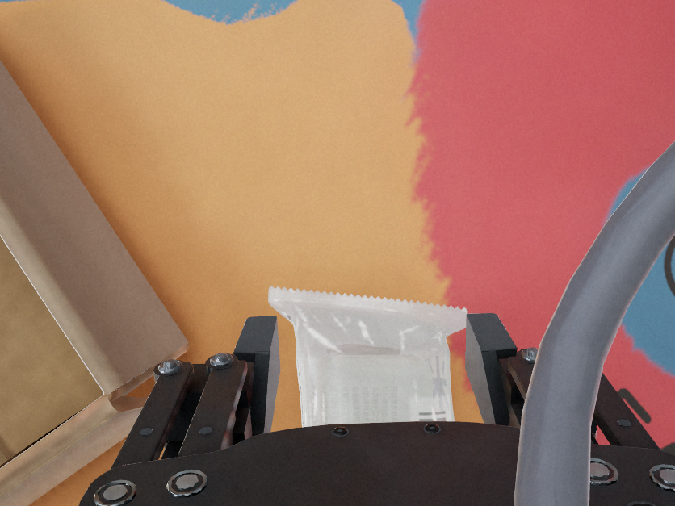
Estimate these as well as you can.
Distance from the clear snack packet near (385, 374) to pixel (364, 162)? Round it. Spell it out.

Eight centimetres.

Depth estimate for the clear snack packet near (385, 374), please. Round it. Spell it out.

Twenty-three centimetres.

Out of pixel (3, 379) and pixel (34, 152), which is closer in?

Pixel (34, 152).

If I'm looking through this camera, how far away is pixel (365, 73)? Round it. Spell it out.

Twenty-six centimetres.

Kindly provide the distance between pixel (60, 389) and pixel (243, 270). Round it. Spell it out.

Eight centimetres.

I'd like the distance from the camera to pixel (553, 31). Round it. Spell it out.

Twenty-seven centimetres.

